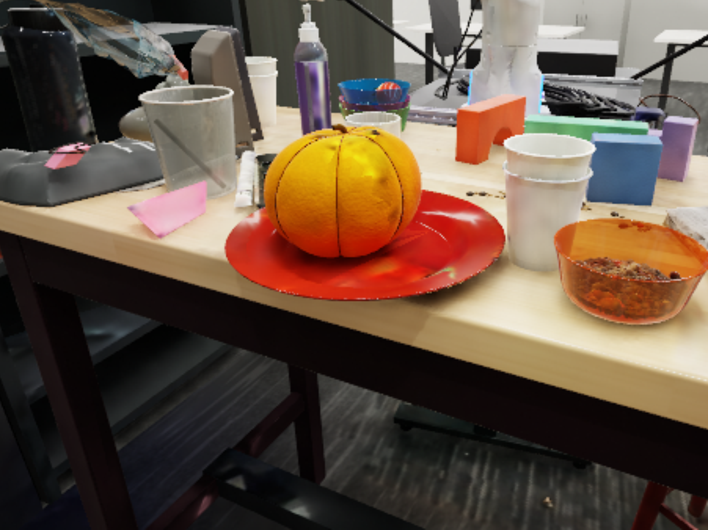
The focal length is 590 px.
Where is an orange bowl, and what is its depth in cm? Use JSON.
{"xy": [650, 297], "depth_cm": 42.2}
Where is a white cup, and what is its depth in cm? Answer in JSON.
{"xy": [558, 149], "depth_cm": 54.4}
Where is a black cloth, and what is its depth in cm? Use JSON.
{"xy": [93, 163], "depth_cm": 70.9}
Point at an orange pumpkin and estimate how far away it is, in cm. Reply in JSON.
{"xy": [319, 203], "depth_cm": 47.9}
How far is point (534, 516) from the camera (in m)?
1.455
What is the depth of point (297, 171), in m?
0.486
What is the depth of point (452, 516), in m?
1.457
